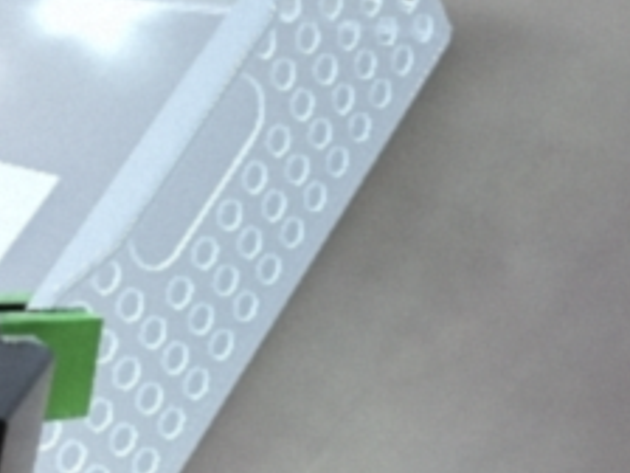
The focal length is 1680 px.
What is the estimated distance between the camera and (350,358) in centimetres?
42.0

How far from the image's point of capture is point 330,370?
16.55 inches

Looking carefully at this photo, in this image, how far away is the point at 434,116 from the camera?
462 millimetres

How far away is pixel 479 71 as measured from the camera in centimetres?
46.5

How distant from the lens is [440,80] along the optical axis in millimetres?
470

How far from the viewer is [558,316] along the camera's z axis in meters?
0.398

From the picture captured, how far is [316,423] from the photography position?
41.1cm

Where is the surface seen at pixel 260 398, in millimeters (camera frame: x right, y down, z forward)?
(-14, 41, 425)

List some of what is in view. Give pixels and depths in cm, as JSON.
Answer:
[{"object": "white plastic basket", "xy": [170, 111], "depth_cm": 38.6}]

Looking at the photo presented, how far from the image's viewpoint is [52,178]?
1.698 feet

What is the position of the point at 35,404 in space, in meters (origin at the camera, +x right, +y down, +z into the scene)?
(-0.050, 0.030, 0.298)

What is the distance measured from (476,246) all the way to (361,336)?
3.7 cm
